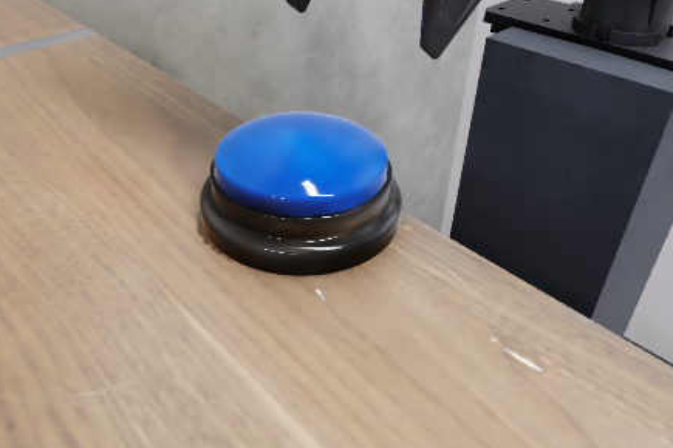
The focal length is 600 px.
**Does the blue button measure wider than 40 mm across? Write 1 for yes and 0 for no.**
1

